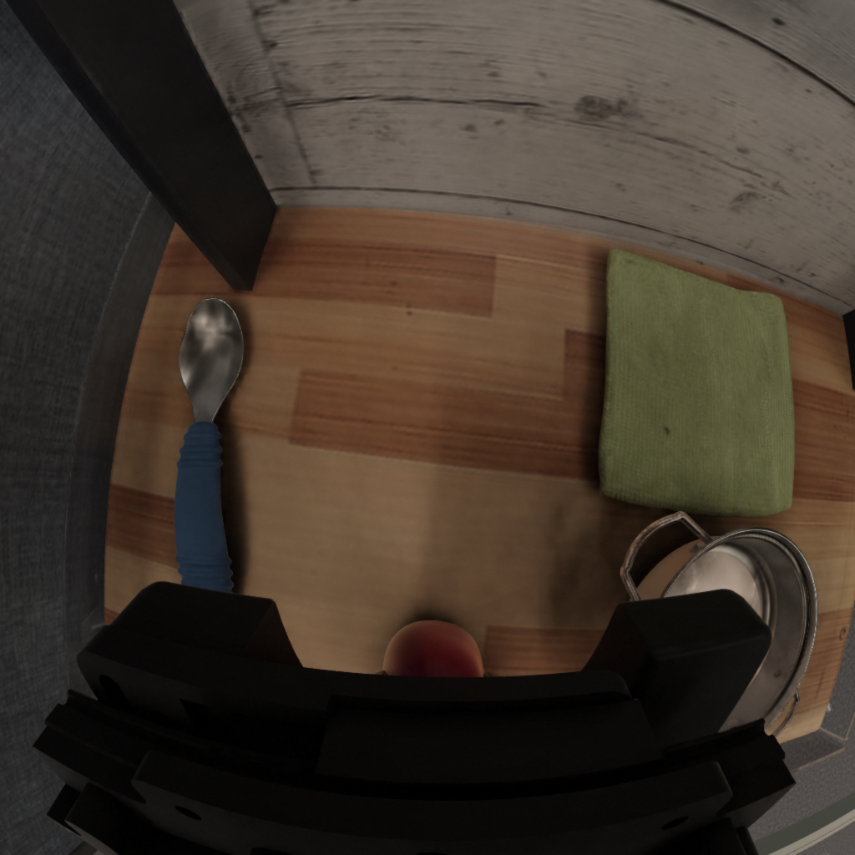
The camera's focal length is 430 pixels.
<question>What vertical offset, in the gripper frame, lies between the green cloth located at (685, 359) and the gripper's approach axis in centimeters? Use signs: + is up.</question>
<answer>+11.0</answer>
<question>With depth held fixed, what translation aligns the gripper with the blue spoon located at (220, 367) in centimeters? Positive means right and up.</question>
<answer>(-9.1, +10.5)</answer>
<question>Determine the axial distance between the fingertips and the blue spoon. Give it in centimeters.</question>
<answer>5.8</answer>
